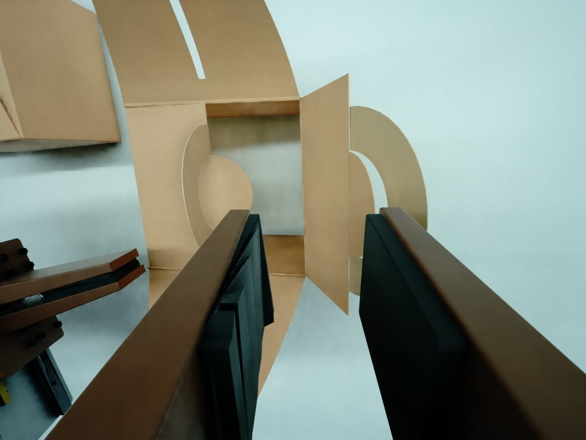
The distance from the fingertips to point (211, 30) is 116 mm.
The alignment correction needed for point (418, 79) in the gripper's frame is 78 mm right and 43 mm up.
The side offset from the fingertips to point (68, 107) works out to 158 mm left.
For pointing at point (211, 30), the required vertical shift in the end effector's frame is up.
